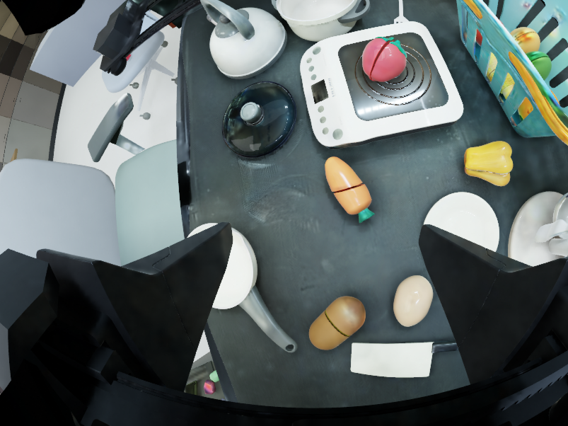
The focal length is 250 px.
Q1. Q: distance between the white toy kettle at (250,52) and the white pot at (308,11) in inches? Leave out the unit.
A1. 5.2

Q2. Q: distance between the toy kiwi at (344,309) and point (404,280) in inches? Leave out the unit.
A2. 2.8

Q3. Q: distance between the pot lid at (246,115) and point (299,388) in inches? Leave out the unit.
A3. 15.1

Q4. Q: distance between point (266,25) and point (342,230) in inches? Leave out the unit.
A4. 11.8

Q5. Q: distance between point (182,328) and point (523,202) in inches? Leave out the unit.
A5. 13.9

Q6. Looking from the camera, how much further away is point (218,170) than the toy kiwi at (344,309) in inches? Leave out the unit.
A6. 4.3

